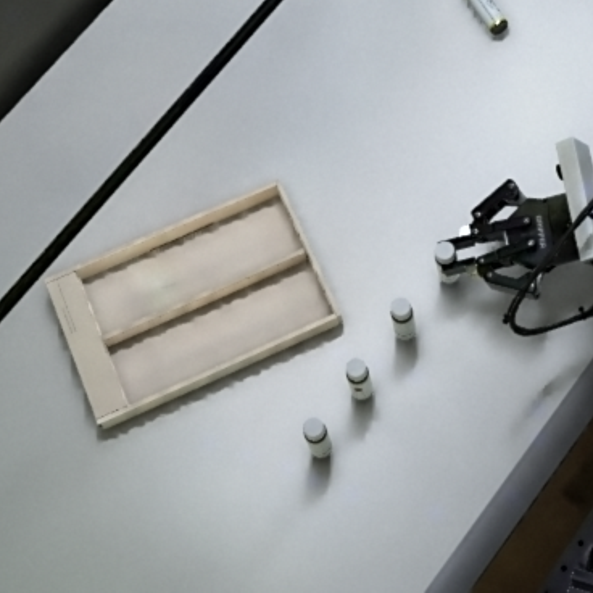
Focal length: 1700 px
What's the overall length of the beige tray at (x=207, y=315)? Roughly 29 centimeters at its longest.
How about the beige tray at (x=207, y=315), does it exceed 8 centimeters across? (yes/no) Yes.
